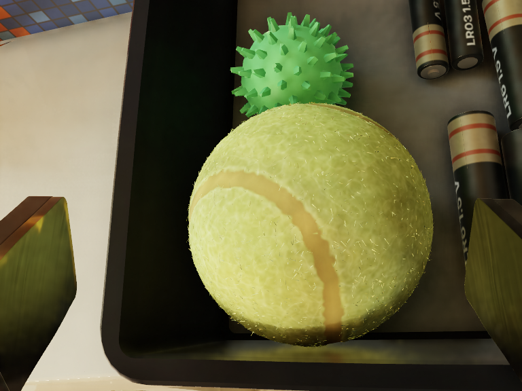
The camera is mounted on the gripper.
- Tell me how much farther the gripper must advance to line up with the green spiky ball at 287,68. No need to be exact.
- Roughly 6 centimeters.
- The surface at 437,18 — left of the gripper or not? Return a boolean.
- False
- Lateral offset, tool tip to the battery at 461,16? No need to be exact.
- Right: 6 centimeters.
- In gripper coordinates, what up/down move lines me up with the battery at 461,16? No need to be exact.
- Up: 4 centimeters.
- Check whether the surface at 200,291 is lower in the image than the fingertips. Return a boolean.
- True.
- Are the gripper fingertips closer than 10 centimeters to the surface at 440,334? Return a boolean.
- True
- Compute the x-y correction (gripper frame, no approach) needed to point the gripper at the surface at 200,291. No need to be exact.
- Left: 2 centimeters, then down: 4 centimeters.
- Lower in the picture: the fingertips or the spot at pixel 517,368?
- The spot at pixel 517,368.
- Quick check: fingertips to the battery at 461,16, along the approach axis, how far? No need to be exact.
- Roughly 8 centimeters.
